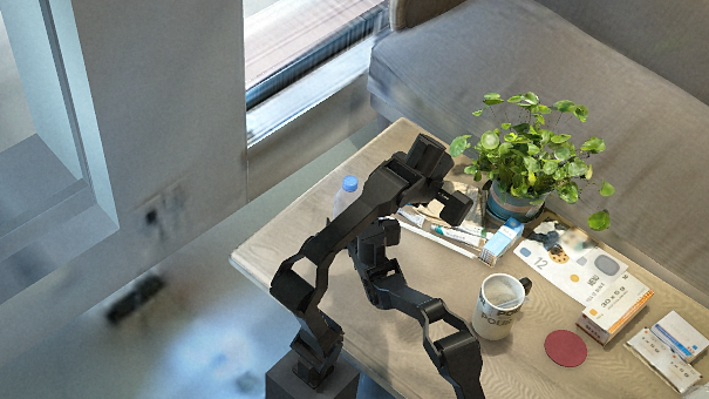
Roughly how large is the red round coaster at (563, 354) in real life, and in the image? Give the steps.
Physical span ~ 8.9 cm
Opposite edges: (546, 338), (585, 358)
Span in pixels = sqrt((585 - 546)**2 + (358 - 338)**2) = 44 px
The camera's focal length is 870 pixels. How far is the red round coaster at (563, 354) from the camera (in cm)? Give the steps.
Depth = focal length * physical span / span in pixels = 870 * 8.9 / 44 = 176.0 cm
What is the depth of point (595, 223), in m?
1.99
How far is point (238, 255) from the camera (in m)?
1.99
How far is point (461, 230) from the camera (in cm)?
204.9
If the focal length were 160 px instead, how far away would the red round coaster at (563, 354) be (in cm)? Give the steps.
Depth = focal length * physical span / span in pixels = 160 * 8.9 / 44 = 32.4 cm
